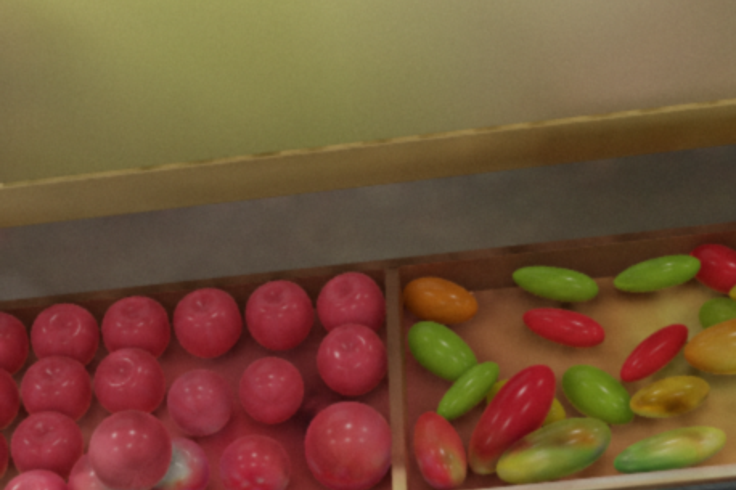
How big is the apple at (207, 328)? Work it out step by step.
Actual size ~ 7.7 cm
Endpoints: (207, 289), (207, 358)
Apparent size = 358 - 289 = 69 px
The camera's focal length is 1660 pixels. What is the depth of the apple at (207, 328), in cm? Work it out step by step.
Distance = focal length * actual size / apparent size = 1660 * 7.7 / 69 = 185.2 cm
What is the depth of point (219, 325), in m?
1.843
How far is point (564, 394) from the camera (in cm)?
176.5
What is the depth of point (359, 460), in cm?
166.9
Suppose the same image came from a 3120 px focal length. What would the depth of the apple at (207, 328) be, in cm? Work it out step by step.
Distance = focal length * actual size / apparent size = 3120 * 7.7 / 69 = 348.2 cm
